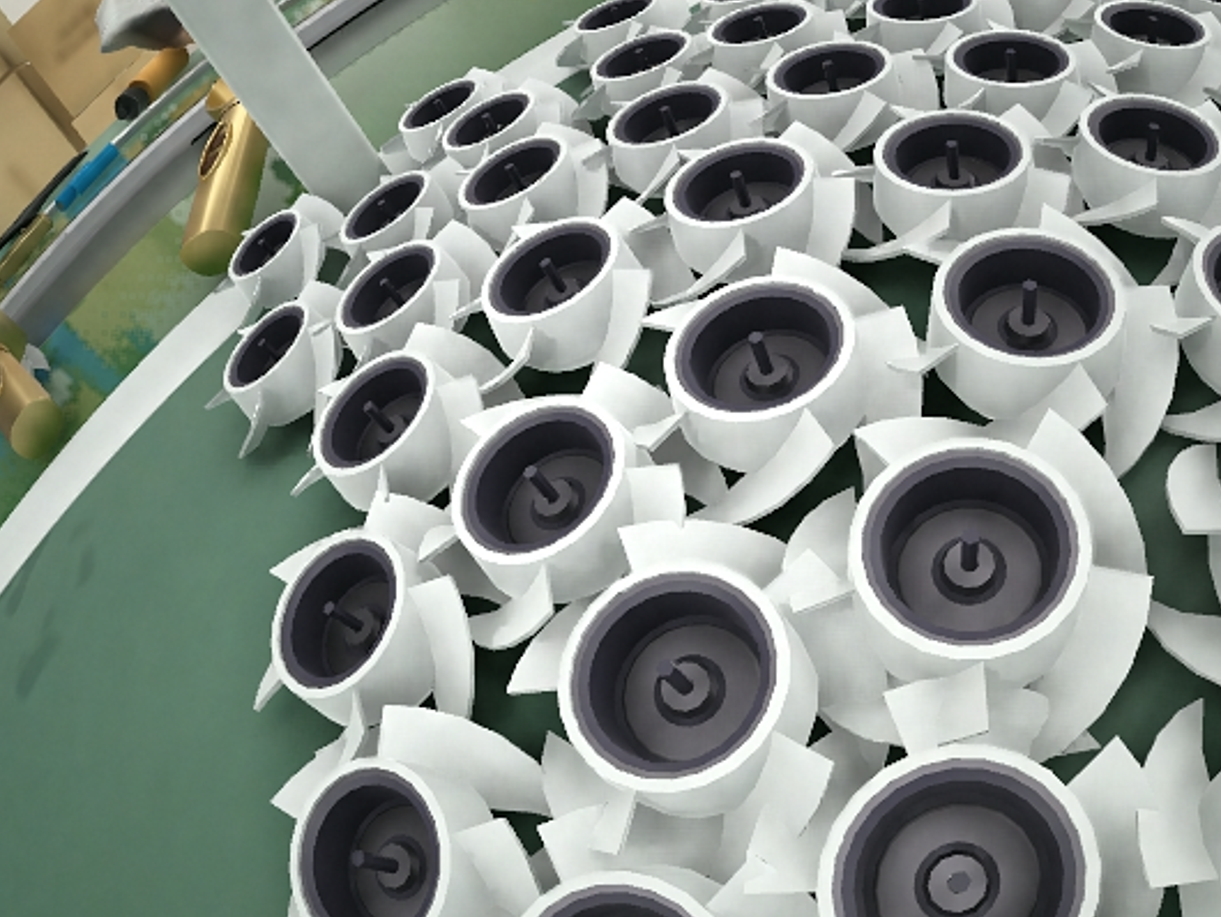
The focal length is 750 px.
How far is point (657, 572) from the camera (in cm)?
8.1
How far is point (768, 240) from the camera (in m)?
0.11
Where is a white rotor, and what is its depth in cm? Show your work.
Position in the image: (768, 376)
Endpoints: (686, 441), (909, 322)
Span in the image = sqrt((909 - 686)**2 + (441 - 322)**2) = 253 px
Real span ~ 3.3 cm
Distance from the camera = focal length * real span / span in the image = 750 * 3.3 / 253 = 9.8 cm
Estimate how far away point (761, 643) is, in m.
0.07
